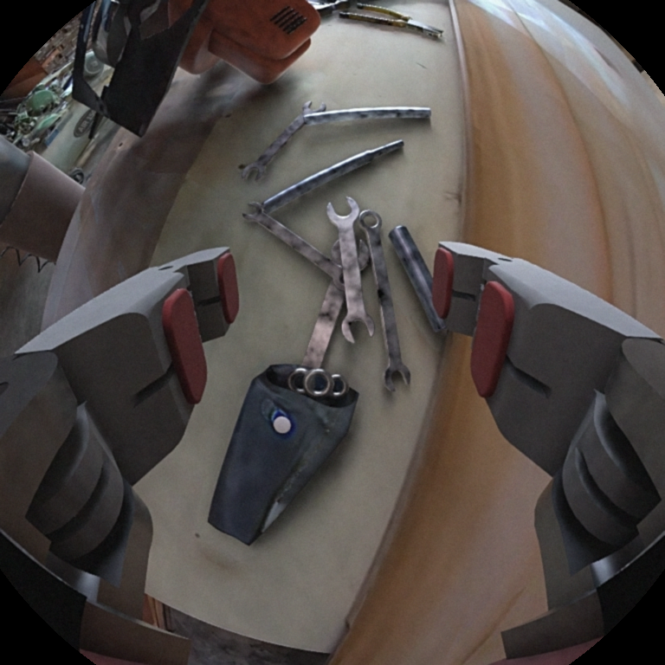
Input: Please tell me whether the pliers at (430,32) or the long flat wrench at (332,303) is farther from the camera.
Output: The pliers
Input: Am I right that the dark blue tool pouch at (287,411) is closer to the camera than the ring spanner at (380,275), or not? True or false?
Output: True
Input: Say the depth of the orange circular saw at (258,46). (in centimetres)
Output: Approx. 17.0 cm
